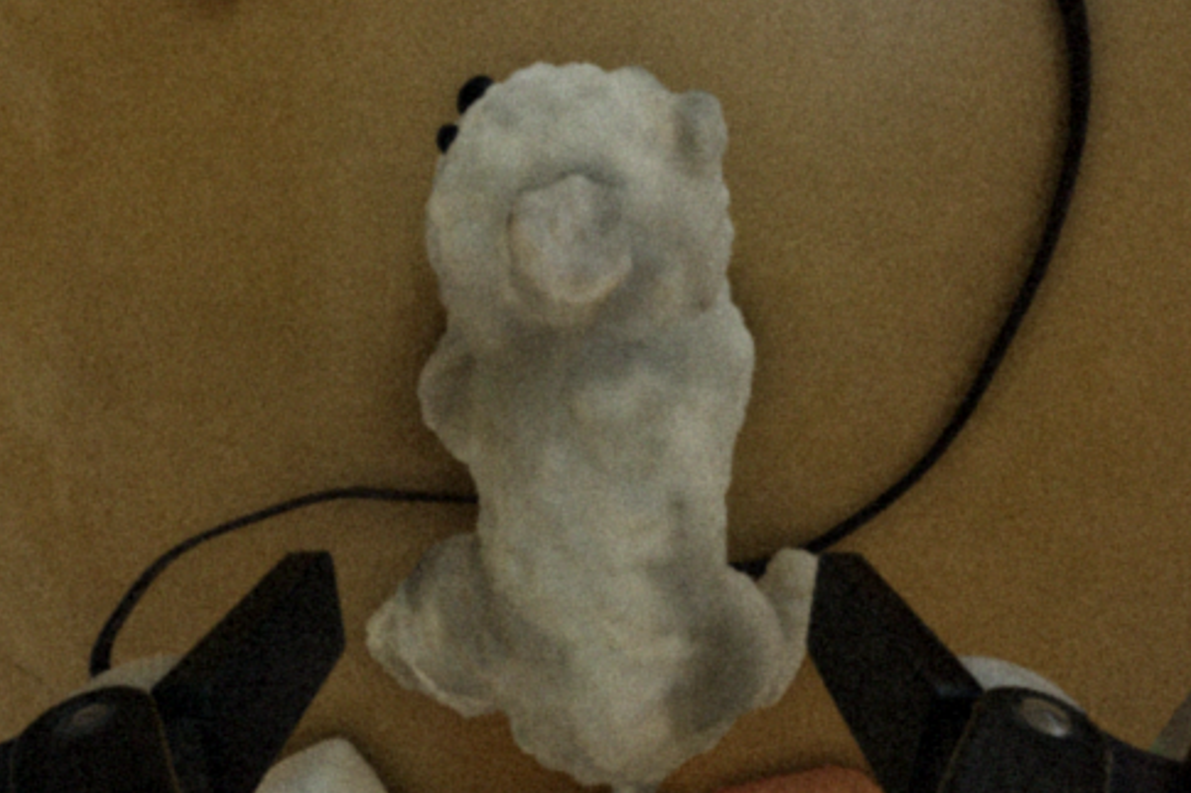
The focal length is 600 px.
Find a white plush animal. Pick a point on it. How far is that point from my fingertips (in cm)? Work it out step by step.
Where the fingertips would meet: at (576, 564), depth ≈ 12.2 cm
White plush animal: at (597, 249), depth ≈ 8.9 cm
Forward = object depth - fingertip depth = 8.9 - 12.2 = -3.3 cm
Right of the fingertips ≈ 0.4 cm
Down from the fingertips ≈ -5.2 cm
Distance = √(forward² + right² + down²) = √((-3.3)² + 0.4² + (-5.2)²) = 6.2 cm
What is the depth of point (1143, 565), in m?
0.21
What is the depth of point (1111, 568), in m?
0.21
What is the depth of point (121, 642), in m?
0.23
